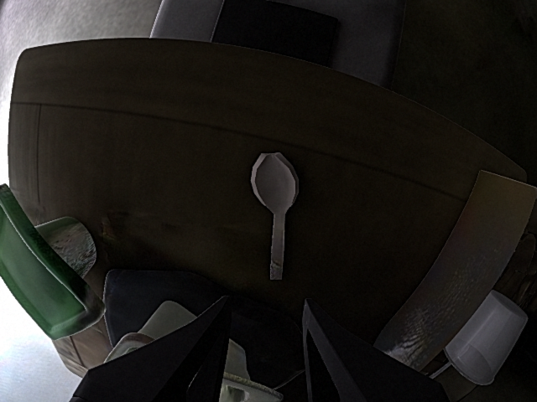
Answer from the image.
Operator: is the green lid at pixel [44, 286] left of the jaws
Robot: yes
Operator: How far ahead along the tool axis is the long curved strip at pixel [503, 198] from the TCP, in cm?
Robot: 6 cm
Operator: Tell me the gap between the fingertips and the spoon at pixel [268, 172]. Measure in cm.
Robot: 10 cm
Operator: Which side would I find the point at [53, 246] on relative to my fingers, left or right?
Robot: left
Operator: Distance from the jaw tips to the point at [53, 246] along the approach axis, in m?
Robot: 0.04 m
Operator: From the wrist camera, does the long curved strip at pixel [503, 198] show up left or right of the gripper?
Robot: right
